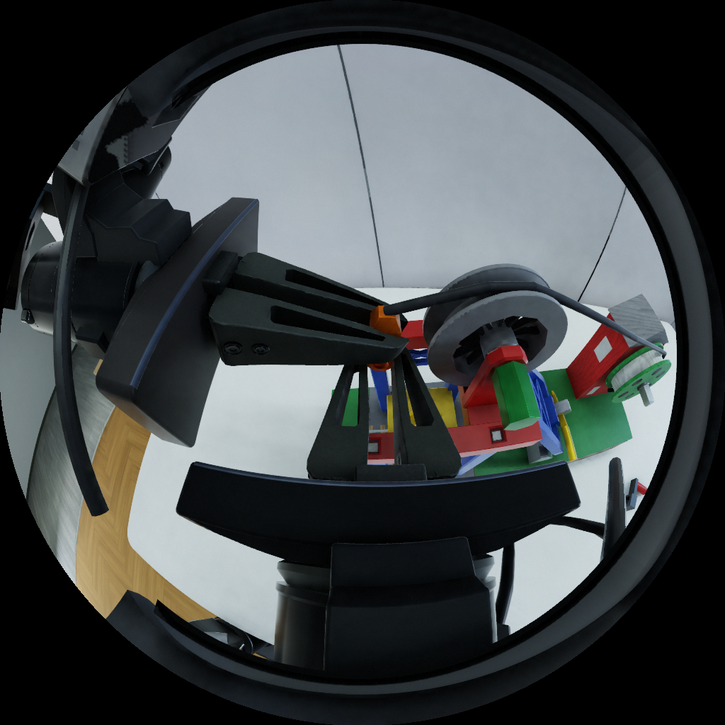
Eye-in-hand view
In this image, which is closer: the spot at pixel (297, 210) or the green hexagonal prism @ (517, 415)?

the green hexagonal prism @ (517, 415)

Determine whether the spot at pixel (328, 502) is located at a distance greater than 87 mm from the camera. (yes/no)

no

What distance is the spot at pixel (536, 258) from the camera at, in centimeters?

32.2 cm

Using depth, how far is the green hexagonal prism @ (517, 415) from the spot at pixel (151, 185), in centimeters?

21.5 cm

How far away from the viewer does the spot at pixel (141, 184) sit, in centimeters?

7.2 cm

